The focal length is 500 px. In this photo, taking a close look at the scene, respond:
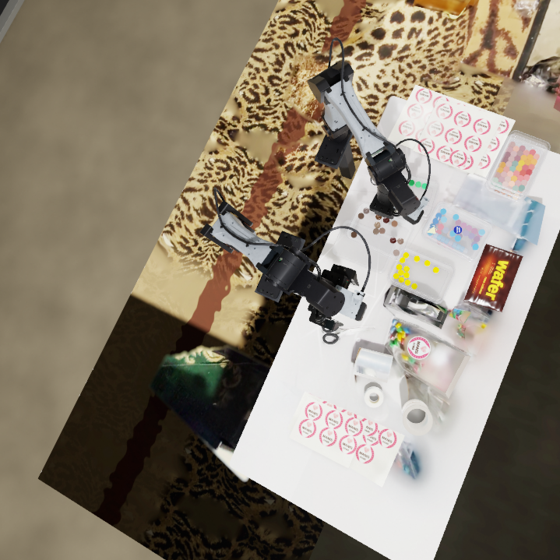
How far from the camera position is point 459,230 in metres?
1.406

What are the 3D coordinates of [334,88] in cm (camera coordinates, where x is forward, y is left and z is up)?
(112.1, -12.4, 43.7)

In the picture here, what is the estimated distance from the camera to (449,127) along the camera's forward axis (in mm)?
1512

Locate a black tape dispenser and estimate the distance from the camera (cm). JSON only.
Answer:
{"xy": [418, 304], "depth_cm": 135.7}

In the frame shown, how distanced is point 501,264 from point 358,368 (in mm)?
510

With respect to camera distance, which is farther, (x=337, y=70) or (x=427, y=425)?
(x=427, y=425)

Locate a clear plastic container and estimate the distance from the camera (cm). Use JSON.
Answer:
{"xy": [523, 153], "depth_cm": 139.3}

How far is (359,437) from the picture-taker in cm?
145.1

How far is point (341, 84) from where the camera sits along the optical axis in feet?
3.649

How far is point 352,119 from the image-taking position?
3.694 ft

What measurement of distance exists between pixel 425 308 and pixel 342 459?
49.3 cm

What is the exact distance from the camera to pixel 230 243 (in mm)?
1094

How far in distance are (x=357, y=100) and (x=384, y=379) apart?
74.8 cm

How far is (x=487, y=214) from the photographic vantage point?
1451mm

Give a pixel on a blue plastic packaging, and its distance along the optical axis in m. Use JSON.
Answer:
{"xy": [533, 227], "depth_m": 1.393}

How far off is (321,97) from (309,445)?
0.959 m

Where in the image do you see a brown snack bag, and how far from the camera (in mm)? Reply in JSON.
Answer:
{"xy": [494, 265], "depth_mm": 1419}

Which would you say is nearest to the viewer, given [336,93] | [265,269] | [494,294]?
[265,269]

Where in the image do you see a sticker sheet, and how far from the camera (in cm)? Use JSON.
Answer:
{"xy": [320, 434], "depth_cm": 147.7}

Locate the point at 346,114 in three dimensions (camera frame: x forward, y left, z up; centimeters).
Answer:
(112.7, -15.1, 37.8)

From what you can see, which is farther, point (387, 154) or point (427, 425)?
point (427, 425)

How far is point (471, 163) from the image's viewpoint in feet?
4.861
